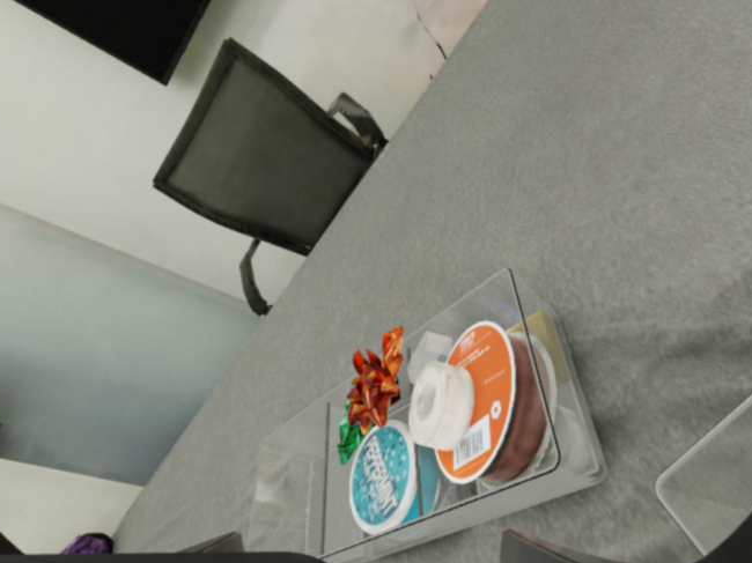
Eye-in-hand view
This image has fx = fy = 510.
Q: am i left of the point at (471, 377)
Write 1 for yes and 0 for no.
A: 1
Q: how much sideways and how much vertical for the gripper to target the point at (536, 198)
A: Right by 136 mm and up by 25 mm.
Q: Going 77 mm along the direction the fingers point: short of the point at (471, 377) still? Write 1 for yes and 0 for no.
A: 1
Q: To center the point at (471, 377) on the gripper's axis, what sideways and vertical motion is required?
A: Right by 64 mm and down by 58 mm.
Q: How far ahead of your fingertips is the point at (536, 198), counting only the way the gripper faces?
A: Approx. 299 mm.
